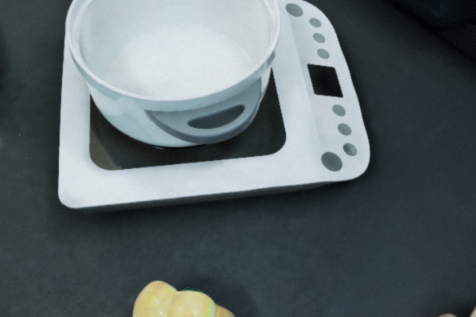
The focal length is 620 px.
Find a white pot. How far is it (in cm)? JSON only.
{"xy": [159, 41], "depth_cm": 40.3}
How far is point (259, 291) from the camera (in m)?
0.34
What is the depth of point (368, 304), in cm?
33.8
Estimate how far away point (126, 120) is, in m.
0.33
